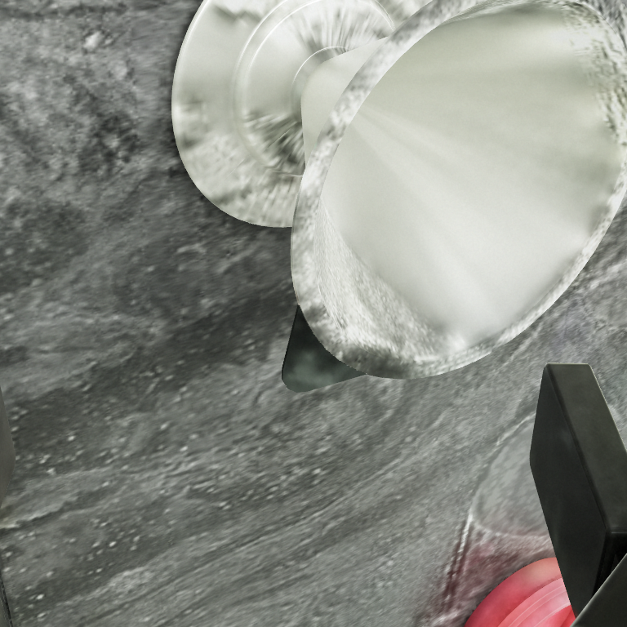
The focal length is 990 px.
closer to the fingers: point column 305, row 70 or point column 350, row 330 point column 350, row 330
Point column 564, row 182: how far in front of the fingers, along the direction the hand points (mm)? about 115 millimeters
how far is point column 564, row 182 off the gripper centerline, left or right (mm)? 79 millimeters to the right
